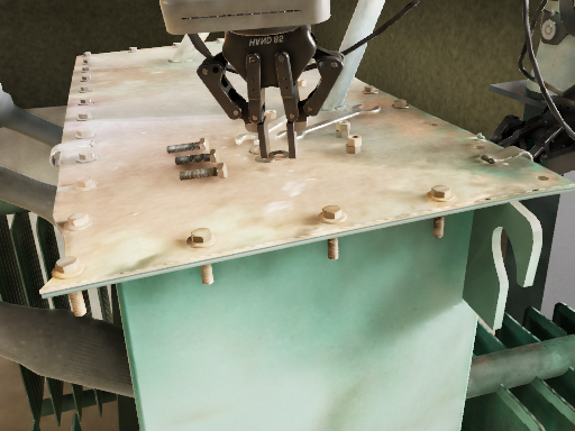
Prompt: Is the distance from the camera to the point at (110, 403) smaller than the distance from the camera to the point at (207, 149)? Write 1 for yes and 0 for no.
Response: 0

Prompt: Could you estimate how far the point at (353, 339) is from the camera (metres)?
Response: 0.551

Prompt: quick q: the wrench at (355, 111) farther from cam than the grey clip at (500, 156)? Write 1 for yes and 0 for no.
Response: 1

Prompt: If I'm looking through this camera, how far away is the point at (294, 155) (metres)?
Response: 0.546

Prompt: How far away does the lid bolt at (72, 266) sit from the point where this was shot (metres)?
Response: 0.399

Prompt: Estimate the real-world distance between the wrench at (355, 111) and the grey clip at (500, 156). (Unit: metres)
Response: 0.216

